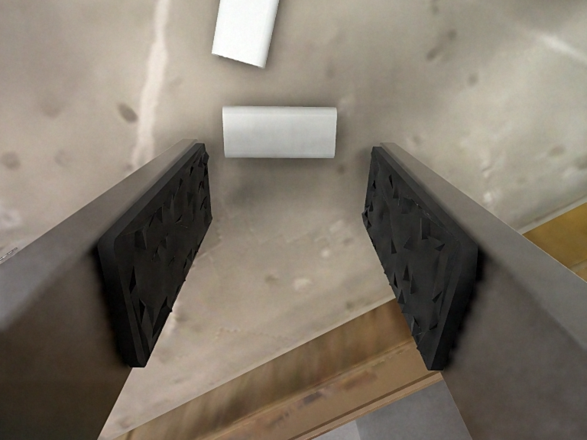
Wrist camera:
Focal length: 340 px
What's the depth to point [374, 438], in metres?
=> Approximately 0.365 metres
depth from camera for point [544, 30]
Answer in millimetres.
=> Approximately 98 millimetres
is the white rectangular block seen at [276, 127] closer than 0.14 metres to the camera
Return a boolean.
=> True
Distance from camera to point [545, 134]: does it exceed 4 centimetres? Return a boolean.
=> True
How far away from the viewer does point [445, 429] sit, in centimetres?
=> Approximately 32.1 centimetres
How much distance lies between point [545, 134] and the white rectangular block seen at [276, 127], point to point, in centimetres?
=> Approximately 8.4 centimetres
